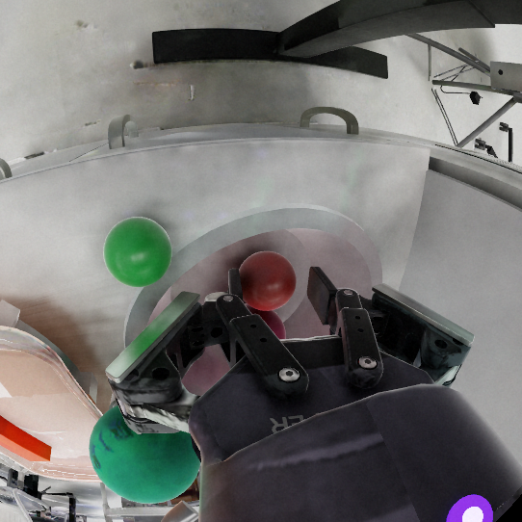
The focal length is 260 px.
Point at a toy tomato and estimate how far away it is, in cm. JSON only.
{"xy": [267, 285], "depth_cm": 15.4}
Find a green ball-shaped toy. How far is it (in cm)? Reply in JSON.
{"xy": [135, 255], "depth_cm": 8.7}
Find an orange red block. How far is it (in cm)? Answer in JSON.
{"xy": [23, 440], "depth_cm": 11.6}
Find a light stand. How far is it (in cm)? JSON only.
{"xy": [465, 140], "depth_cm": 55.3}
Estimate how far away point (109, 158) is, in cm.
9.0
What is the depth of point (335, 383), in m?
0.070
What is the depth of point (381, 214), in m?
0.136
